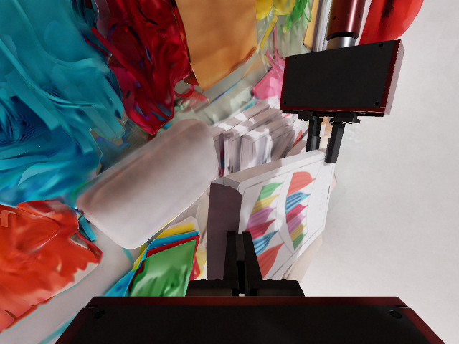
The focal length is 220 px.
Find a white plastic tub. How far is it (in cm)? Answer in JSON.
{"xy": [138, 185], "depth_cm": 27.6}
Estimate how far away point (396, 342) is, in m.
0.08
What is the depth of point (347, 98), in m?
0.30
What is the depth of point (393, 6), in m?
0.64
